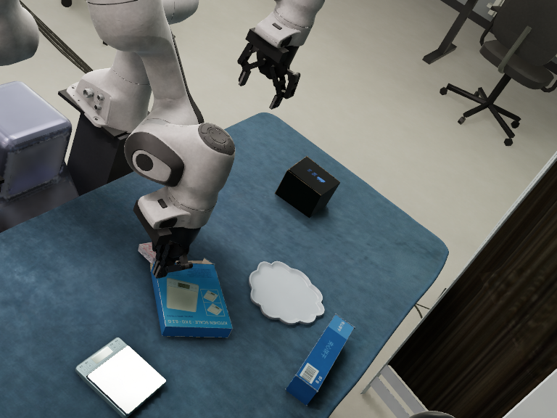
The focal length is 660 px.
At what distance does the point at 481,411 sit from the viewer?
2.02m

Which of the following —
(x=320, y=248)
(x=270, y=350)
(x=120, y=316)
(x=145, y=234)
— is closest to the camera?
(x=120, y=316)

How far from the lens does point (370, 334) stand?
1514 mm

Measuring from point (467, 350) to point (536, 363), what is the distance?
0.22 m

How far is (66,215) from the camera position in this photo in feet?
4.62

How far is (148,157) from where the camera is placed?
108.4 centimetres

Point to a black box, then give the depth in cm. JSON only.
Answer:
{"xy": [295, 190], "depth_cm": 172.9}

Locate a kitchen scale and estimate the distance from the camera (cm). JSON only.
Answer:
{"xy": [135, 382], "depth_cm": 115.6}

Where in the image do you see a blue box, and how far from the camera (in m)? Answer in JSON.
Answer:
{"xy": [306, 375], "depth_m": 1.276}

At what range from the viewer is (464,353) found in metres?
2.03

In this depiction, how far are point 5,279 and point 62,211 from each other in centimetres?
22.8

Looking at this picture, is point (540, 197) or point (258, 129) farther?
point (258, 129)

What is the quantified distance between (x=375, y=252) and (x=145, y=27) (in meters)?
0.97

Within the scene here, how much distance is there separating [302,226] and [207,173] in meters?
0.65

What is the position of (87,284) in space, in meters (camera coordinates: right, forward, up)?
(-0.374, 1.295, -0.148)

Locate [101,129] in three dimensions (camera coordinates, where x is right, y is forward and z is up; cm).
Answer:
(-44.7, 167.4, 20.1)

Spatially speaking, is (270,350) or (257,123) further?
(257,123)

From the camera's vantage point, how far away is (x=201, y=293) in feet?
4.44

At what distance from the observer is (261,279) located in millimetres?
1497

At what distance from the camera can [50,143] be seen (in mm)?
1570
